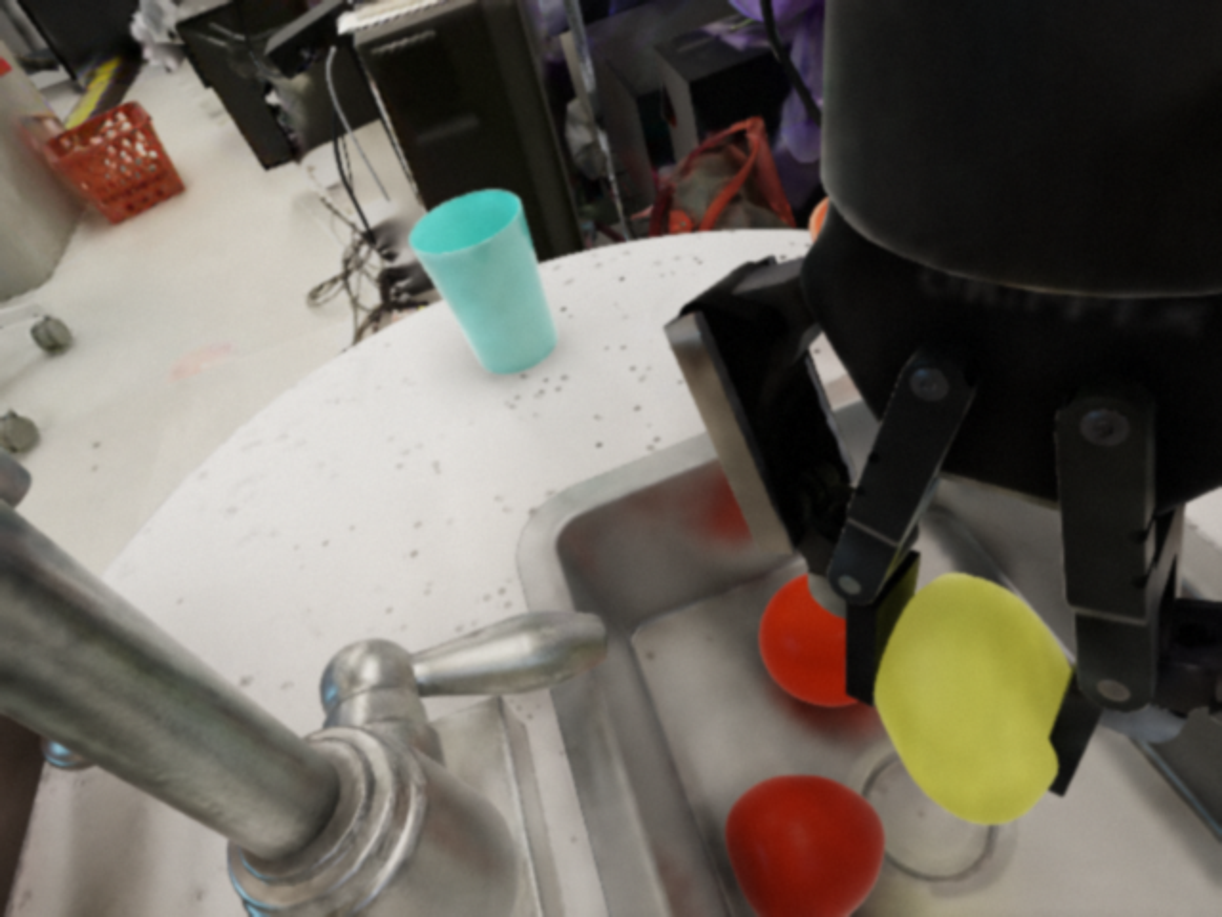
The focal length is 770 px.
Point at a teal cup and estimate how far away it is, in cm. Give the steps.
Location: (503, 331)
Opposite edges: (453, 198), (535, 364)
Span in the image = √((535 − 453)² + (364 − 198)²) = 185 px
True span ≈ 7.8 cm
Distance from the camera = focal length × true span ÷ span in the image = 770 × 7.8 ÷ 185 = 32.5 cm
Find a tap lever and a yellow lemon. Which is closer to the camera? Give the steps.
Tap lever: pixel (552, 646), depth ≈ 20.5 cm
Yellow lemon: pixel (957, 642), depth ≈ 16.2 cm
Comparison: 16.2 < 20.5
Closer to the camera: yellow lemon
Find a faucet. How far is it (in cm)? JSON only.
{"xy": [222, 767], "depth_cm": 11.6}
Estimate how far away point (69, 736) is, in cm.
10.0
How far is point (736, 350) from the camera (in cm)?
15.2
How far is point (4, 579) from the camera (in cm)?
8.7
